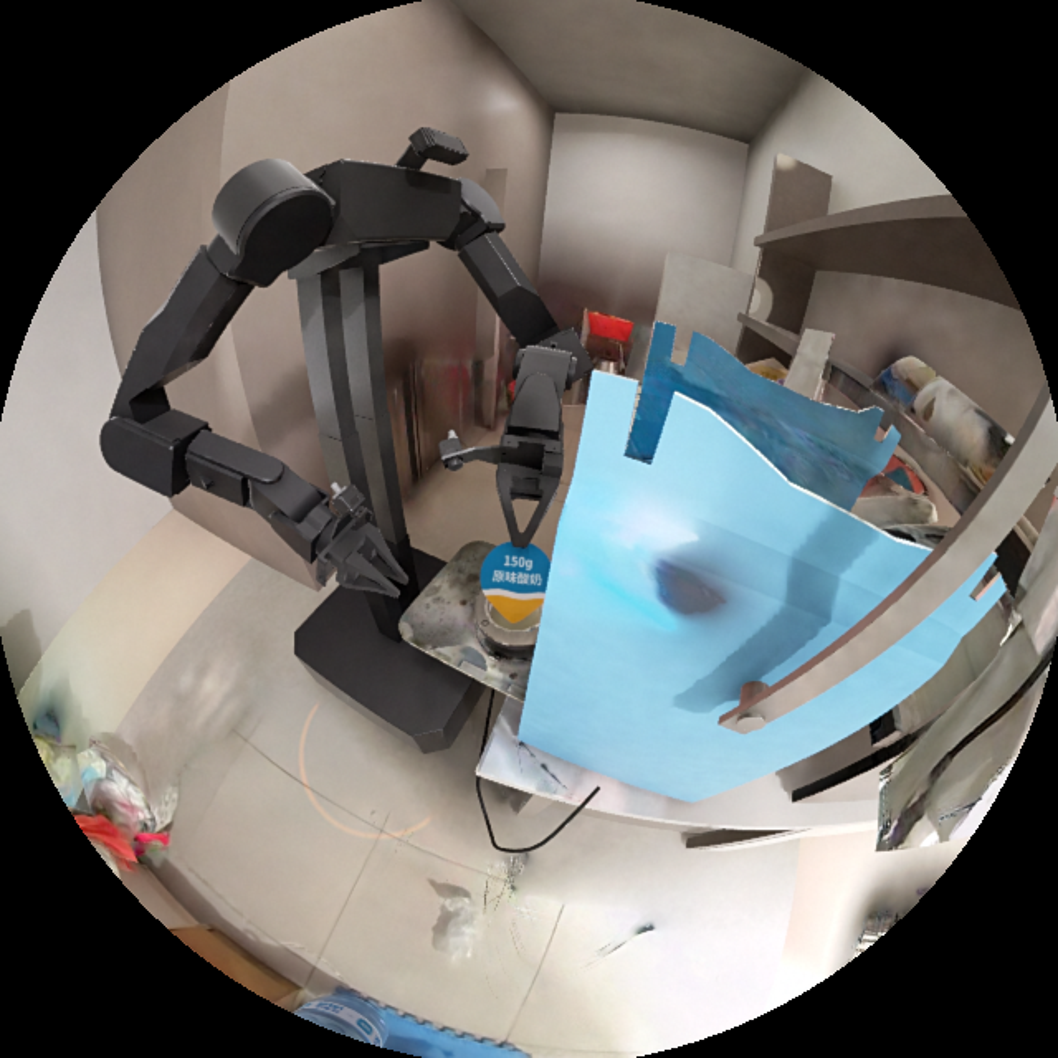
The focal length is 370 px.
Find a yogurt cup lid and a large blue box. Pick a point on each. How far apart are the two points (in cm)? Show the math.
Yogurt cup lid: pixel (505, 564), depth ≈ 38.0 cm
Large blue box: pixel (667, 612), depth ≈ 17.2 cm
Offset across the image ≈ 9.3 cm
Depth offset = 38.0 − 17.2 = 20.8 cm
Straight-line distance = √(offset across the image² + depth offset²) = √(9.3² + 20.8²) = 22.8 cm
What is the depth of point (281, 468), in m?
0.404
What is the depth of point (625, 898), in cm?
69.1
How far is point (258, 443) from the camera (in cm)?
96.5
